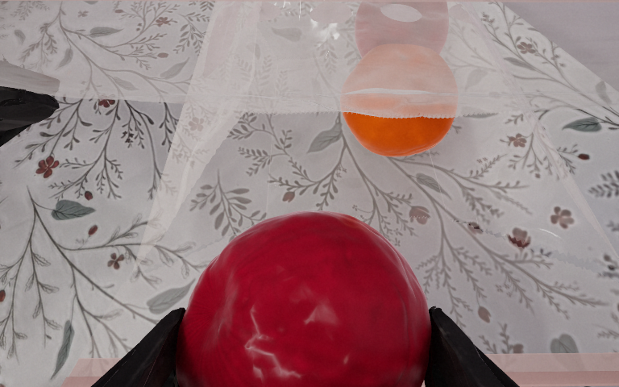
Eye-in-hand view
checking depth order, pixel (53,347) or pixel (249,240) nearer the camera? pixel (249,240)
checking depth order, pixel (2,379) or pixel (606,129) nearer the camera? pixel (2,379)
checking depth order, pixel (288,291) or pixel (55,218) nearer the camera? pixel (288,291)
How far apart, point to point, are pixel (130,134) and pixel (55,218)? 8.8 cm
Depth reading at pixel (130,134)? 28.8 cm
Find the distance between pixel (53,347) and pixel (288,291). 23.7 cm
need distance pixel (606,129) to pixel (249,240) 34.1 cm
